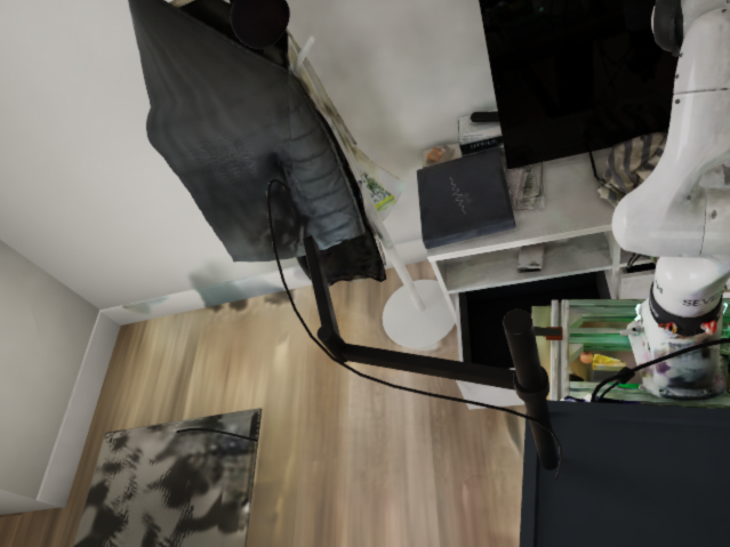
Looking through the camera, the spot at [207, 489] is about 2.1 metres away.
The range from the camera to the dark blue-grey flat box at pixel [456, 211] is 1.6 metres.
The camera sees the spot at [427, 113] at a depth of 1.8 metres.
